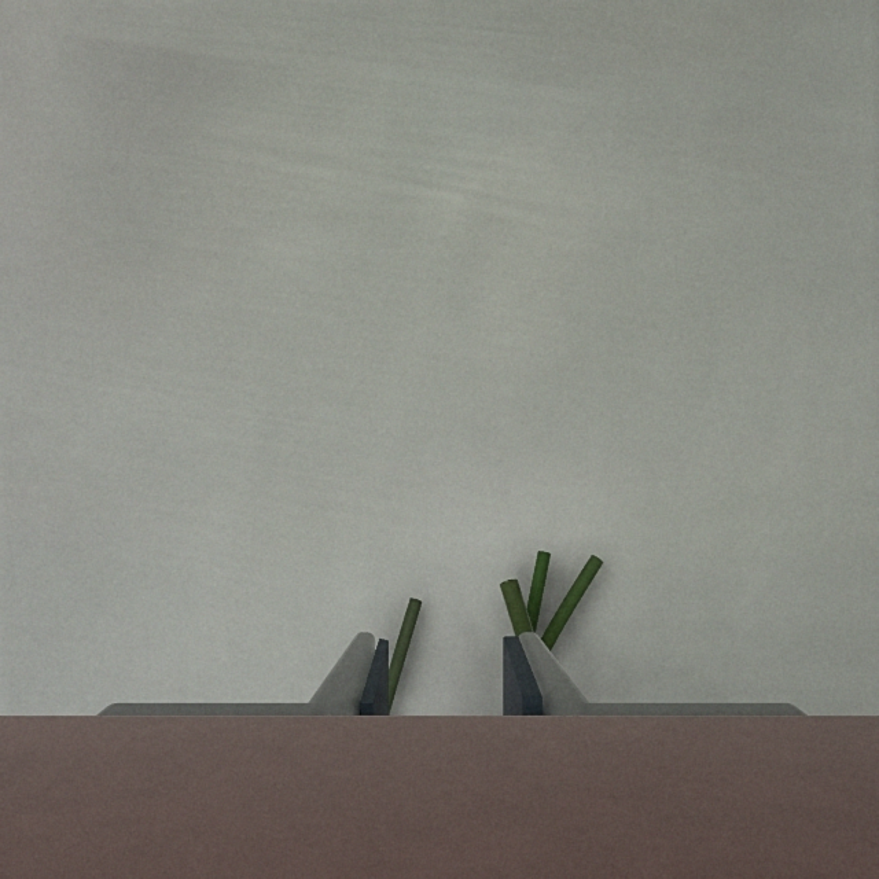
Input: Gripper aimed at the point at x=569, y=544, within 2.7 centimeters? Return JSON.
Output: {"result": false}
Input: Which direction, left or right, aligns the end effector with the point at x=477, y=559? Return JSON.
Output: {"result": "right"}
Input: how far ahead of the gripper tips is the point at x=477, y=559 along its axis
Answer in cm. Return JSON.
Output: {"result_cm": 10.5}
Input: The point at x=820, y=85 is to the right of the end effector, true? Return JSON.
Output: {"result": true}
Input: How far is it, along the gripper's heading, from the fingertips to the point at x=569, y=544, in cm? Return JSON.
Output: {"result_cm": 10.2}
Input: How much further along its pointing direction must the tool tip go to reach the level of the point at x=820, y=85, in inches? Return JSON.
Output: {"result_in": 5.1}
